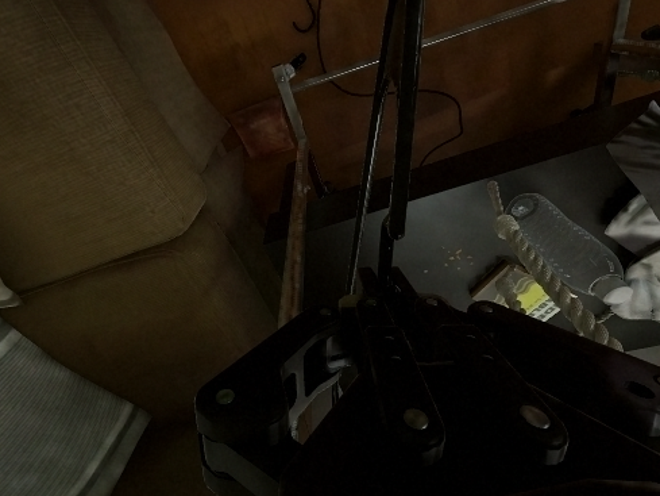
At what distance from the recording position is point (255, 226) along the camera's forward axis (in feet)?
3.031

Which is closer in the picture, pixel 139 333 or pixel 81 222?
pixel 81 222

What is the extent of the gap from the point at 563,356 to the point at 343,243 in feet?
1.481

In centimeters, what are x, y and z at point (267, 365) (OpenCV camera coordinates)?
(-1.8, 3.2, 9.2)

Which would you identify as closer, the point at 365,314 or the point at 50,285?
the point at 365,314

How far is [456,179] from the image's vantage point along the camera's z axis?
509mm

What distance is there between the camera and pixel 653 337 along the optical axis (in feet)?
2.452

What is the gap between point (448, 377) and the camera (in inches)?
3.66

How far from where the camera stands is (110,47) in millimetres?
415

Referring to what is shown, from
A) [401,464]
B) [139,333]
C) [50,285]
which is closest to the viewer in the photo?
[401,464]

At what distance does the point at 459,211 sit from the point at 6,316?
2.850 ft

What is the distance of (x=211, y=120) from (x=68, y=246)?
16.85 inches

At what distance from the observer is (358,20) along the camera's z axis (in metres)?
0.717

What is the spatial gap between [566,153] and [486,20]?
1.197 feet

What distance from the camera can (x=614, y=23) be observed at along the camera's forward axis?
647 mm

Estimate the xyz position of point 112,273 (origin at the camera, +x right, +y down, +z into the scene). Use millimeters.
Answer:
(-384, 40, 549)

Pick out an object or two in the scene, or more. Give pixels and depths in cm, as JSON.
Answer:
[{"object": "reddish square", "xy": [266, 116], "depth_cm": 81.0}, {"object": "white rope", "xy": [566, 306], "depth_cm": 22.5}, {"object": "clear bottle", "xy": [548, 235], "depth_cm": 43.3}]

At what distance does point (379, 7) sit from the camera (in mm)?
704
